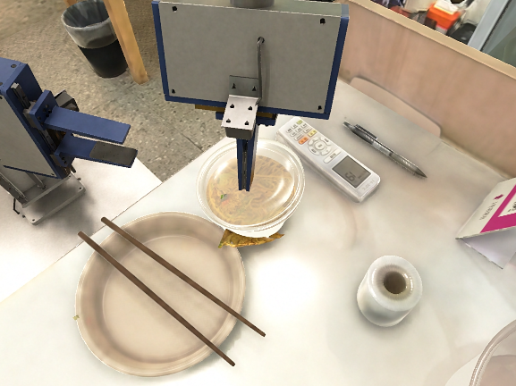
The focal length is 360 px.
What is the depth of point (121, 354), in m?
0.394
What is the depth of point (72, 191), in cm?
103.8
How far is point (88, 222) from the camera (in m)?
1.001
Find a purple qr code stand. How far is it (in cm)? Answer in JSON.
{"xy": [497, 222], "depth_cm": 41.1}
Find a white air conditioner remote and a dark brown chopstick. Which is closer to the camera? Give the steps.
White air conditioner remote: at (323, 160), depth ~ 50.2 cm
Dark brown chopstick: at (92, 243), depth ~ 43.3 cm
Comparison: 43.3 < 50.2
Answer: dark brown chopstick
